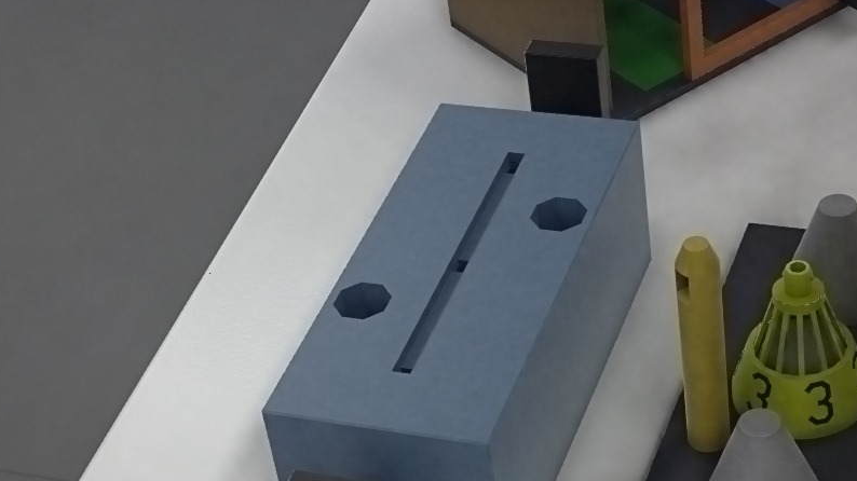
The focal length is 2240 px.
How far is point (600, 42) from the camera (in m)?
1.252
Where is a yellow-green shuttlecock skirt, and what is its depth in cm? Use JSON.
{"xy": [798, 290], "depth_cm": 102.7}
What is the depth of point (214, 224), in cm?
262.1
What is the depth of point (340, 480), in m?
0.949
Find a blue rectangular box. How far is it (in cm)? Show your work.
Location: (456, 282)
Opposite edges: (343, 270), (599, 381)
Size in the image = sqrt((599 - 343)^2 + (381 - 270)^2) = 279 px
Physical size: about 14.1 cm
Distance = focal length * physical size / size in the image = 2240 * 14.1 / 279 = 113.2 cm
